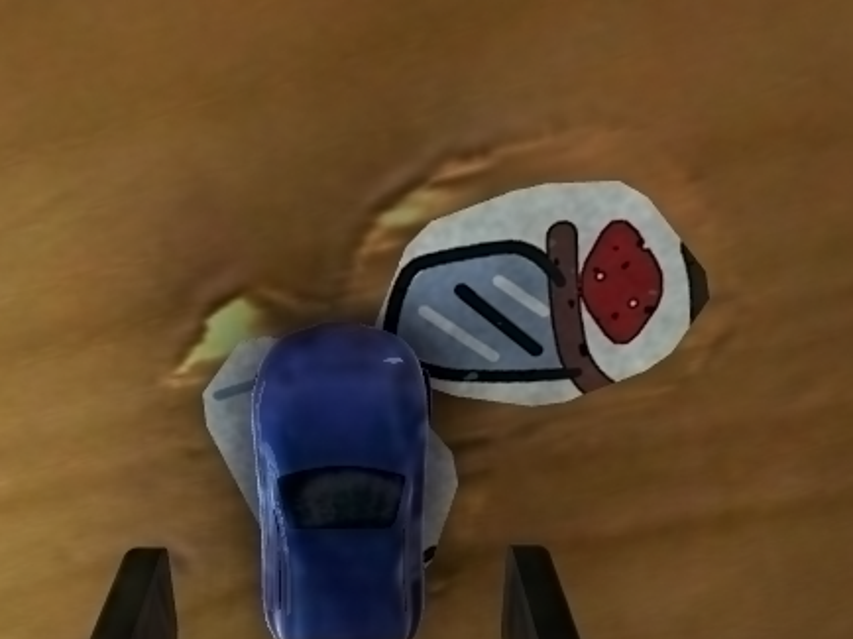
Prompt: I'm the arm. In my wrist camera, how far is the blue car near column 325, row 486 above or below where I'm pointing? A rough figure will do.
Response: 1 centimeter up

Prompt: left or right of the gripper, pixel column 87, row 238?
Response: left

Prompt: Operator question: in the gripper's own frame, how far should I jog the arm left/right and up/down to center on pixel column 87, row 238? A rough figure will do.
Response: left 4 centimeters / up 5 centimeters

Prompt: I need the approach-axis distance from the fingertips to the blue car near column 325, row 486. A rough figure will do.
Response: about 1 centimeter

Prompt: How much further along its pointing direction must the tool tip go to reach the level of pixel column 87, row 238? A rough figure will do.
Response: about 3 centimeters

